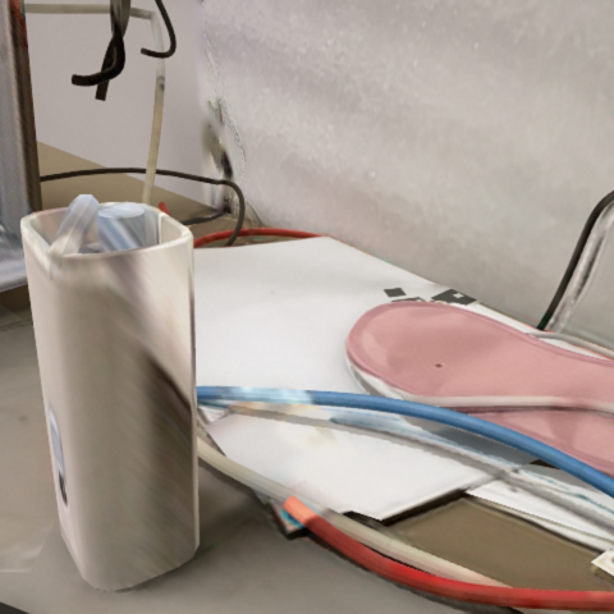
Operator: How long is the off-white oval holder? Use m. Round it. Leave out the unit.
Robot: 0.11
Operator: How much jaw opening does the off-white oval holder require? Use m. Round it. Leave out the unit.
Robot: 0.04
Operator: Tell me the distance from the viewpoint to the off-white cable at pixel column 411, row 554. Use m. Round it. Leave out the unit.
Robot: 0.22
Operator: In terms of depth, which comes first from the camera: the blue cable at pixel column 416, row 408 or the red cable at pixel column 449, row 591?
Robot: red cable
